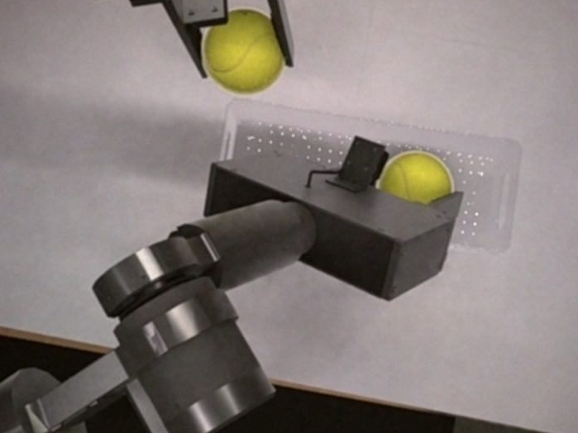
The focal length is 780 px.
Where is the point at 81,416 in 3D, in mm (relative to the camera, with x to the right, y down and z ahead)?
(-114, 110, 431)

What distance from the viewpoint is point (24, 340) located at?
903 mm

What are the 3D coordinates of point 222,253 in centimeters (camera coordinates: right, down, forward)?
(-3.8, 2.1, 45.1)

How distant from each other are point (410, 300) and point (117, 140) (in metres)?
0.313

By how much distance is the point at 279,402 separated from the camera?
0.896 m

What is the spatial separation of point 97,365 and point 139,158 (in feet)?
1.161

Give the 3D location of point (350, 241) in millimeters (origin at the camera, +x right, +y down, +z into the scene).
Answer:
(41, 17, 520)

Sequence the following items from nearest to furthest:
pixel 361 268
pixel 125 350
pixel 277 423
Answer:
1. pixel 125 350
2. pixel 361 268
3. pixel 277 423

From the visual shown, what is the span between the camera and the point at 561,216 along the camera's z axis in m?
0.730

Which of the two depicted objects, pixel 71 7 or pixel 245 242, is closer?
pixel 245 242

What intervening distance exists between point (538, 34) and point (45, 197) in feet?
1.612

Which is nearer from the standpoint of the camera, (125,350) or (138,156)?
(125,350)

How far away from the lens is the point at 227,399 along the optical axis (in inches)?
15.41

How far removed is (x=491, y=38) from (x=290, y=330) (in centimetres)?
33.6

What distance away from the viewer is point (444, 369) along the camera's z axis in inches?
28.31

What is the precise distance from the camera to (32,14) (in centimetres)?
74.9

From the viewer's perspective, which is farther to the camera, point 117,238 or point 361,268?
point 117,238

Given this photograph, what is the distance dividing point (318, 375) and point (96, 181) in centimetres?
27.5

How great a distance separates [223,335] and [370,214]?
0.556 ft

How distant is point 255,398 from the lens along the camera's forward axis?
0.398 meters

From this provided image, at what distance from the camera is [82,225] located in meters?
0.733

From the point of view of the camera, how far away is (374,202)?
0.560 meters

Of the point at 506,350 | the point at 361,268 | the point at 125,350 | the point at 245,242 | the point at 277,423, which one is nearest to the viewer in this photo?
the point at 125,350
